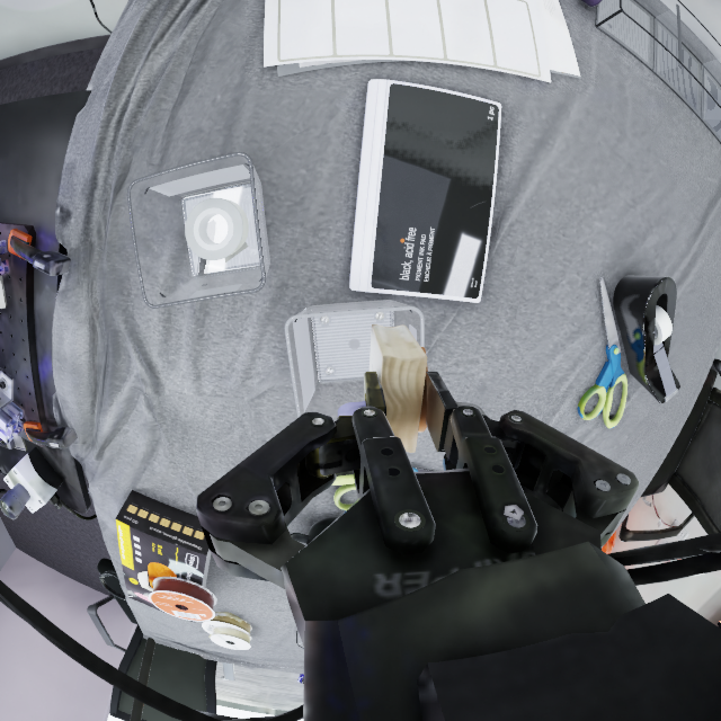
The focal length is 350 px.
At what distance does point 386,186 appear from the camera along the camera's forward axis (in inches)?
10.60

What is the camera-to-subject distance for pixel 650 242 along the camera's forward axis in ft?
1.016

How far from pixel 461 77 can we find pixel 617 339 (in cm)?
33.7

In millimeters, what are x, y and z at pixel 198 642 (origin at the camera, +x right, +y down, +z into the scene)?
(-381, 665, 582)

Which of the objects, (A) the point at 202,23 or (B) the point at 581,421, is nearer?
(A) the point at 202,23

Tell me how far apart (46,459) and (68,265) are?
32.1 cm

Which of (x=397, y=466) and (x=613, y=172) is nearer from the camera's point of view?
(x=397, y=466)

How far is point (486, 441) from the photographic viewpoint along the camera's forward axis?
103 mm

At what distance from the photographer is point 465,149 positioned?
259 millimetres

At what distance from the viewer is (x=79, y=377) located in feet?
1.034

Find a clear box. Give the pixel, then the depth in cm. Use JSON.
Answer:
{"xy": [163, 219], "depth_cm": 24.8}

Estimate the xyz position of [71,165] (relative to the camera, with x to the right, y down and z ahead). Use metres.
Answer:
(-0.298, -0.202, 0.237)

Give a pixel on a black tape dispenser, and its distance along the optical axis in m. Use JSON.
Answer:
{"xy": [634, 305], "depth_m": 0.291}

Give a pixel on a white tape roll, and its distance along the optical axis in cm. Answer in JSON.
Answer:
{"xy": [220, 249], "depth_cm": 27.3}

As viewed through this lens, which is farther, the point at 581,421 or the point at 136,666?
the point at 136,666

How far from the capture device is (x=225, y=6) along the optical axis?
0.200m

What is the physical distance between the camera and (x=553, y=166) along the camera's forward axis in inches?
10.98

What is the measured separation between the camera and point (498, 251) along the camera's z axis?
311 mm

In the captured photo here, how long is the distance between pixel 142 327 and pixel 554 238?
43.1cm

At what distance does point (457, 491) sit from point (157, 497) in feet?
1.512
